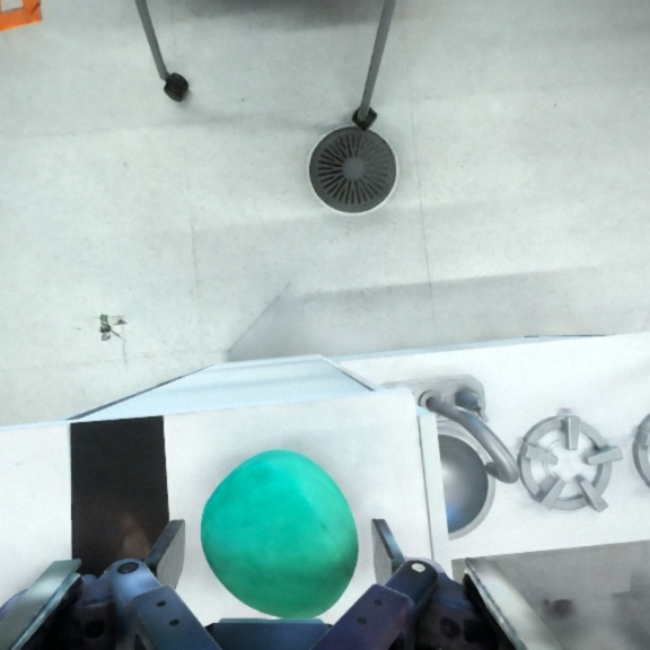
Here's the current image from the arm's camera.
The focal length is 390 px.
Q: fingertip offset to pixel (91, 514) in gripper frame? Report lengths in cm.
left: 9.5, up: 0.0 and forward: 1.4
Before grasping pixel (414, 380), what lateral and vertical alignment move is needed? Report lengths in cm.
right: 18.8 and up: 2.6
Is pixel (103, 498) positioned to the left or right of the gripper in this frame?
left
